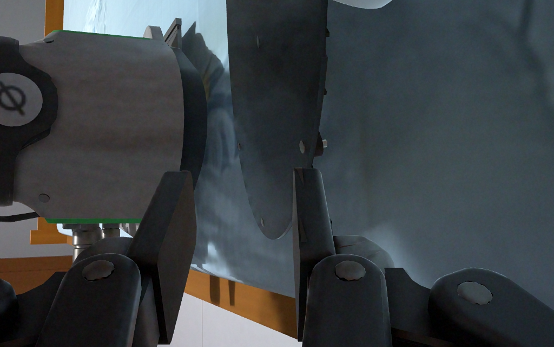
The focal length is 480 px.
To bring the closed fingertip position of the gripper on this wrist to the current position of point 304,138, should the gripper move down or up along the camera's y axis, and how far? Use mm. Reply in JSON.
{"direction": "up", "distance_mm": 20}

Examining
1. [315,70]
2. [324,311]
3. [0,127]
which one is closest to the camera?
[324,311]

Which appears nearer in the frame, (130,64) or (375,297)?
(375,297)

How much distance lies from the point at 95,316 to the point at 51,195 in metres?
0.290

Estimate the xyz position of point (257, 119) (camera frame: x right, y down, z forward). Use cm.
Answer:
(-1.0, -2.7, 24.3)

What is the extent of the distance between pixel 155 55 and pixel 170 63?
15 mm

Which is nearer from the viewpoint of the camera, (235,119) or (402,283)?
(402,283)

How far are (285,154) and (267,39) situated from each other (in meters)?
0.048

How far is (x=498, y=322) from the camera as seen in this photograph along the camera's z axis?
6.7 cm

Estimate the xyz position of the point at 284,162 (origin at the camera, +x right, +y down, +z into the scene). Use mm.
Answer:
(3, -4, 203)

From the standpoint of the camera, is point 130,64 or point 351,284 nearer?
point 351,284

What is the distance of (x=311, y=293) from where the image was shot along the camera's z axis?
7.5cm

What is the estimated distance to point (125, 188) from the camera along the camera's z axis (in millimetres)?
341

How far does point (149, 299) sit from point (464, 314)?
0.172 feet

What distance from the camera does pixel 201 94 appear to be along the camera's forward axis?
0.353 meters

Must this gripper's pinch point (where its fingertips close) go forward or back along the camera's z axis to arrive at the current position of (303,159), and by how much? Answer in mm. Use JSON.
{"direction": "forward", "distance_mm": 52}

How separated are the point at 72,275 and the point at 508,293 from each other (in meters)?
0.068

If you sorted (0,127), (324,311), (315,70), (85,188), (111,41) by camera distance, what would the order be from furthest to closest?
1. (111,41)
2. (85,188)
3. (0,127)
4. (315,70)
5. (324,311)

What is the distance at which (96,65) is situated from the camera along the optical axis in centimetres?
33.4

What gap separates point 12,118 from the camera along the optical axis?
29.5cm

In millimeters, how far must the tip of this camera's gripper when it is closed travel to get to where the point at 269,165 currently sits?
110

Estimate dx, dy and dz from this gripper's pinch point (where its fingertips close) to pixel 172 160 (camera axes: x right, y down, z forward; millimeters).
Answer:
(-65, -17, 215)

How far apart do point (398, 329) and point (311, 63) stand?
0.321ft

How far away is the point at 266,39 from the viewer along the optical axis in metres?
0.199

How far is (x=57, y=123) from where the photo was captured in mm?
310

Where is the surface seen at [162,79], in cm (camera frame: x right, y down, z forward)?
(-8.2, -6.7, 34.2)

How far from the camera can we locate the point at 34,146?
307mm
